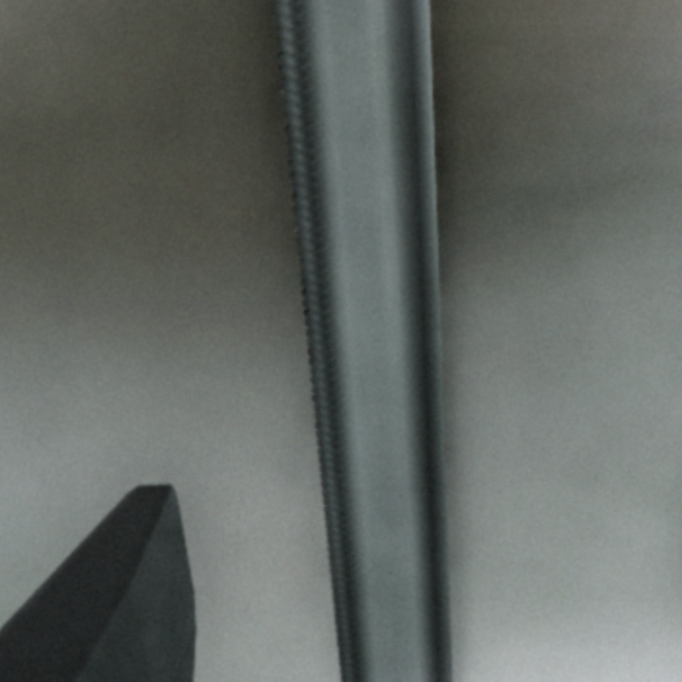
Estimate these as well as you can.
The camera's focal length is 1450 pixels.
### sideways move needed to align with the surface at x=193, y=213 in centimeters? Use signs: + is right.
-2.0

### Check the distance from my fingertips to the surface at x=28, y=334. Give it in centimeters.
4.1

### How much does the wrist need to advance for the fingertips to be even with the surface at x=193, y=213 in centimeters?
2.1

